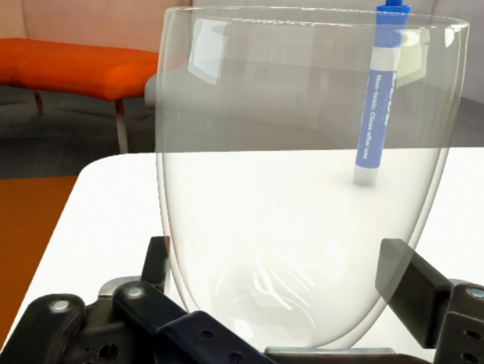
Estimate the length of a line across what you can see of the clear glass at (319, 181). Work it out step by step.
Real span ~ 7.5 cm
Edges: (156, 171), (437, 189)
Span in the image = sqrt((437 - 156)**2 + (189 - 171)**2) = 282 px
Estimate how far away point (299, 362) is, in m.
0.090
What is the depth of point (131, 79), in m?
1.712
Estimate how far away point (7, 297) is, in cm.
109.5
